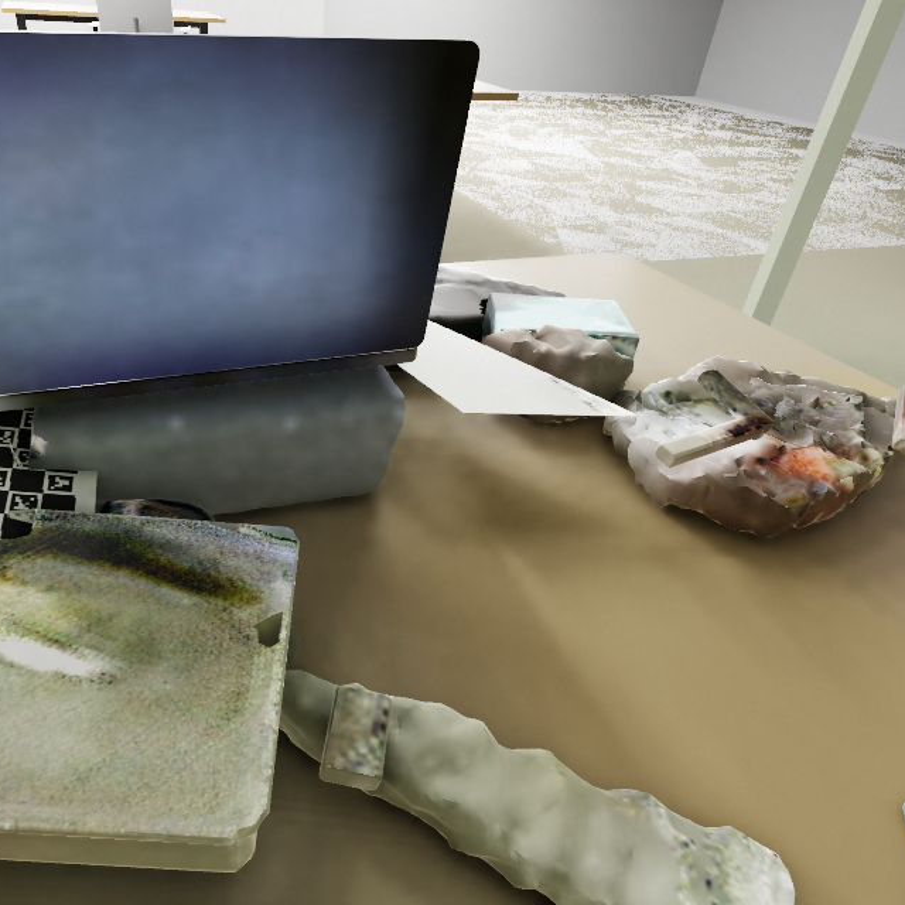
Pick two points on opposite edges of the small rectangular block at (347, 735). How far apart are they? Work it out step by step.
Real span ≈ 3.0 cm
Opposite edges: (326, 732), (386, 743)
Span in pixels = √((386 - 326)² + (743 - 732)²) = 61 px
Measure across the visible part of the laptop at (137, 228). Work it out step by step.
Real span ≈ 23.1 cm
Opposite edges: (135, 394), (141, 32)
Span in pixels = √((141 - 135)² + (394 - 32)²) = 362 px
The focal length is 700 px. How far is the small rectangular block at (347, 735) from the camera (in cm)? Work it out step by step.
Depth = focal length · real span / span in pixels = 700 · 3.0 / 61 = 34.4 cm
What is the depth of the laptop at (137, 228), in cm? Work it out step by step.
Depth = focal length · real span / span in pixels = 700 · 23.1 / 362 = 44.7 cm
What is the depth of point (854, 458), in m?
0.637
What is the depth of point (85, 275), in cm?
43.8
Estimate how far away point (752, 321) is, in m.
1.028
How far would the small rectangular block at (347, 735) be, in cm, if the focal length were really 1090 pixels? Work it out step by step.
Depth = focal length · real span / span in pixels = 1090 · 3.0 / 61 = 53.6 cm
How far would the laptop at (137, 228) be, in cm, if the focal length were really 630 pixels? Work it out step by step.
Depth = focal length · real span / span in pixels = 630 · 23.1 / 362 = 40.2 cm
